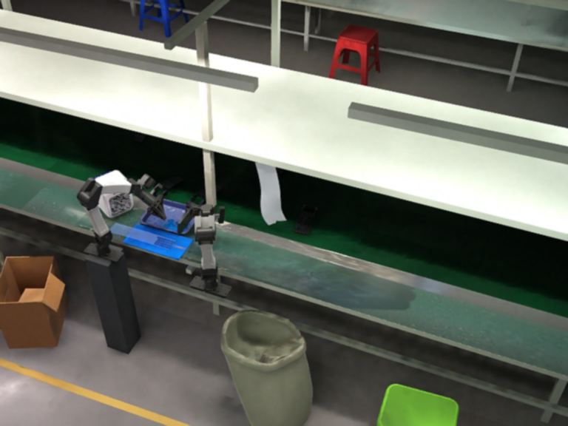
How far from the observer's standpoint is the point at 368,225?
3703 mm

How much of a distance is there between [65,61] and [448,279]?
2481 millimetres

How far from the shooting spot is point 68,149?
4.208 metres

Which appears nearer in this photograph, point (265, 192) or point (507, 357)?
point (507, 357)

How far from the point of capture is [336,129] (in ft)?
11.324

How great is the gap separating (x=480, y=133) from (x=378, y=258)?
1131 millimetres

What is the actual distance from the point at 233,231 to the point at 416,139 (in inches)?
41.96

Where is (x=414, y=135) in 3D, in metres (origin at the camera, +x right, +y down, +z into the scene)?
(0.655, -0.388, 3.418)

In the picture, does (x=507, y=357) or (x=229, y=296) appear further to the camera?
(x=229, y=296)

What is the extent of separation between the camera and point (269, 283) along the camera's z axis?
10.965ft

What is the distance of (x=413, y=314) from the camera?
3201 mm

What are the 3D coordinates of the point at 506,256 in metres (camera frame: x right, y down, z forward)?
(1.156, 0.225, 3.540)

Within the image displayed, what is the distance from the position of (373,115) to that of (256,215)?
4.205ft

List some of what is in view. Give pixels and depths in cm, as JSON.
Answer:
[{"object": "black housing", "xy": [177, 180], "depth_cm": 394.7}, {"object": "hanging white strip", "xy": [271, 190], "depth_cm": 341.6}, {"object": "green bag", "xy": [254, 351], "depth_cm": 355.2}, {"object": "blue mat", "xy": [168, 249], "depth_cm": 350.7}, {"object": "post", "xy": [203, 92], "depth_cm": 316.5}]

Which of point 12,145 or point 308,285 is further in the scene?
point 12,145

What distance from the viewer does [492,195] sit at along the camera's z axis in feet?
10.022

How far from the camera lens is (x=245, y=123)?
11.411 feet

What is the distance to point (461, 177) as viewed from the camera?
315.3 cm
